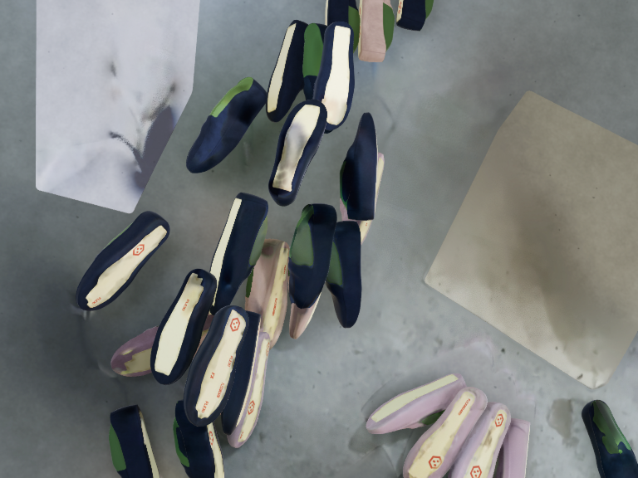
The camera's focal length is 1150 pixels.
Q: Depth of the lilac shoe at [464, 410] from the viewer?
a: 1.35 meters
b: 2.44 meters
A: b: 2.44 meters
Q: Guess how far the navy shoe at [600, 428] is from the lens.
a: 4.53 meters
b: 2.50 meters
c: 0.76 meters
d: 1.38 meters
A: b: 2.50 meters
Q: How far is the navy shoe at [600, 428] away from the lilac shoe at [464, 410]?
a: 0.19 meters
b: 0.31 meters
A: b: 0.31 meters
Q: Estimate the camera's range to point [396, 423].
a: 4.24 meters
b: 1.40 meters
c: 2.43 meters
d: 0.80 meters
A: c: 2.43 meters
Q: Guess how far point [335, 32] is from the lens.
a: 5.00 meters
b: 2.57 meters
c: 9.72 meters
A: b: 2.57 meters
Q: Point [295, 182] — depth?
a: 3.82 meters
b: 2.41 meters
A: b: 2.41 meters
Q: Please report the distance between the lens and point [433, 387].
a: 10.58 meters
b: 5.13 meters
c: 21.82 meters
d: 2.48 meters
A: d: 2.48 meters
